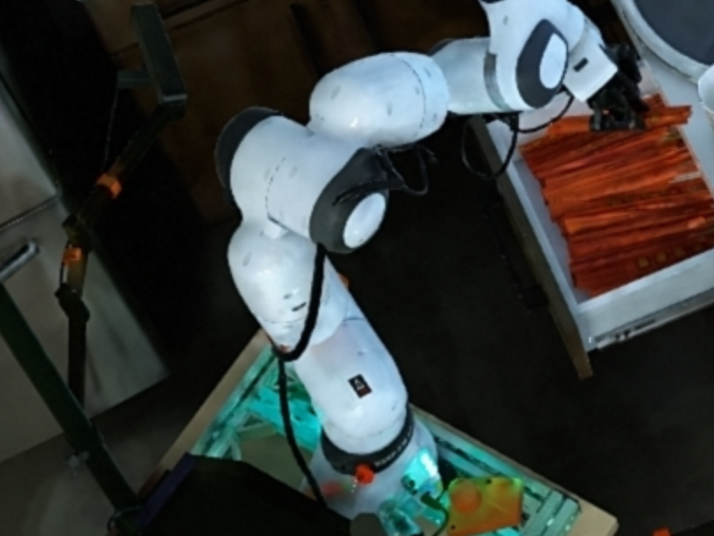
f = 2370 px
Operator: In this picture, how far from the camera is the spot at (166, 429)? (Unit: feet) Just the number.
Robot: 14
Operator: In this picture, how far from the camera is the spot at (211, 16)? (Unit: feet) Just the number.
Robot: 13
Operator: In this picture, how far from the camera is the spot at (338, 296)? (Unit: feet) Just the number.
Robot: 9
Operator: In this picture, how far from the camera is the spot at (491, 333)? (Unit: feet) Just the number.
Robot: 14
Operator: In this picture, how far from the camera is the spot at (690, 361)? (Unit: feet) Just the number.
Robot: 13
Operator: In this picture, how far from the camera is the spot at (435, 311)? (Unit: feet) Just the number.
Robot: 14
